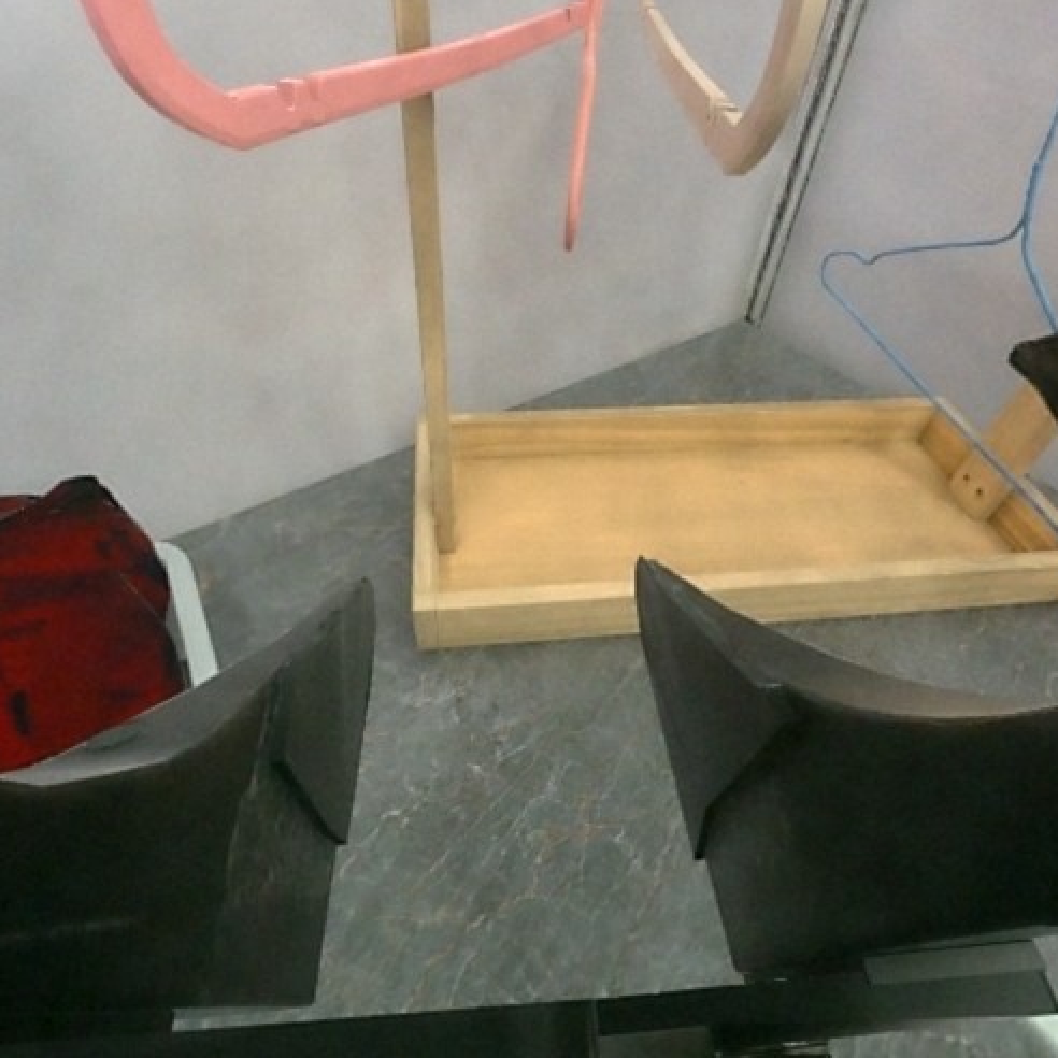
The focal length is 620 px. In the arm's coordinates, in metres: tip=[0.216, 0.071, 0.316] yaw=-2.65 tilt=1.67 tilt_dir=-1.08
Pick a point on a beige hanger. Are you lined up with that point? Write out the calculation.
Beige hanger: at (697, 99)
Where the gripper would land if lowered straight down: (497, 907)
Offset right in the picture ≈ 0.084 m
Offset up in the picture ≈ 0.186 m
Picture right, in the arm's axes = (cos(yaw), sin(yaw)) = (cos(-2.65), sin(-2.65)) = (-0.882, -0.472)
Picture up, in the arm's axes = (-sin(yaw), cos(yaw)) = (0.472, -0.882)
Move = offset right · picture right + offset up · picture up = 0.084 · (-0.882, -0.472) + 0.186 · (0.472, -0.882) = (0.014, -0.204) m
Target = tip + move = (0.216, 0.071) + (0.014, -0.204) = (0.230, -0.133) m
Length of the move = √(0.014² + (-0.204)²) = 0.204 m
Lined up (within 0.02 m)? 0.204 ≥ 0.02, so no
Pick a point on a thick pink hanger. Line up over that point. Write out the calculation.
Thick pink hanger: at (183, 102)
Where the gripper would land if lowered straight down: (497, 907)
Offset right in the picture ≈ -0.083 m
Offset up in the picture ≈ 0.114 m
Picture right, in the arm's axes = (cos(yaw), sin(yaw)) = (cos(-2.65), sin(-2.65)) = (-0.882, -0.472)
Picture up, in the arm's axes = (-sin(yaw), cos(yaw)) = (0.472, -0.882)
Move = offset right · picture right + offset up · picture up = -0.083 · (-0.882, -0.472) + 0.114 · (0.472, -0.882) = (0.127, -0.061) m
Target = tip + move = (0.216, 0.071) + (0.127, -0.061) = (0.343, 0.010) m
Length of the move = √(0.127² + (-0.061)²) = 0.141 m
Already lined up (within 0.02 m)? 0.141 ≥ 0.02, so no
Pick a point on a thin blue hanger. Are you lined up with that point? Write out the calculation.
Thin blue hanger: at (1024, 237)
Where the gripper would land if lowered straight down: (497, 907)
Offset right in the picture ≈ 0.339 m
Offset up in the picture ≈ 0.275 m
Picture right, in the arm's axes = (cos(yaw), sin(yaw)) = (cos(-2.65), sin(-2.65)) = (-0.882, -0.472)
Picture up, in the arm's axes = (-sin(yaw), cos(yaw)) = (0.472, -0.882)
Move = offset right · picture right + offset up · picture up = 0.339 · (-0.882, -0.472) + 0.275 · (0.472, -0.882) = (-0.169, -0.403) m
Target = tip + move = (0.216, 0.071) + (-0.169, -0.403) = (0.047, -0.332) m
Length of the move = √((-0.169)² + (-0.403)²) = 0.437 m
Lined up (within 0.02 m)? 0.437 ≥ 0.02, so no
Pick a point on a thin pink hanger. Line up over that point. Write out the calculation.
Thin pink hanger: at (575, 173)
Where the gripper would land if lowered straight down: (497, 907)
Offset right in the picture ≈ 0.026 m
Offset up in the picture ≈ 0.108 m
Picture right, in the arm's axes = (cos(yaw), sin(yaw)) = (cos(-2.65), sin(-2.65)) = (-0.882, -0.472)
Picture up, in the arm's axes = (-sin(yaw), cos(yaw)) = (0.472, -0.882)
Move = offset right · picture right + offset up · picture up = 0.026 · (-0.882, -0.472) + 0.108 · (0.472, -0.882) = (0.028, -0.108) m
Target = tip + move = (0.216, 0.071) + (0.028, -0.108) = (0.244, -0.037) m
Length of the move = √(0.028² + (-0.108)²) = 0.112 m
Already lined up (within 0.02 m)? 0.112 ≥ 0.02, so no
